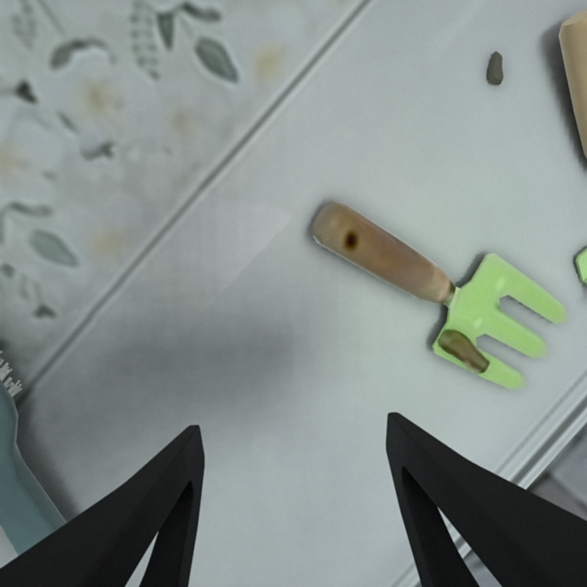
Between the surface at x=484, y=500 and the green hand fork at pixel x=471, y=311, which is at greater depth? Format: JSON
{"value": "green hand fork at pixel x=471, y=311"}
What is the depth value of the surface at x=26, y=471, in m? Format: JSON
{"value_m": 0.17}
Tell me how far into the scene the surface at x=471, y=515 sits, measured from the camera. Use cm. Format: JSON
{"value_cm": 6}
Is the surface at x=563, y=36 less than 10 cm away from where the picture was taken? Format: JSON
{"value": false}
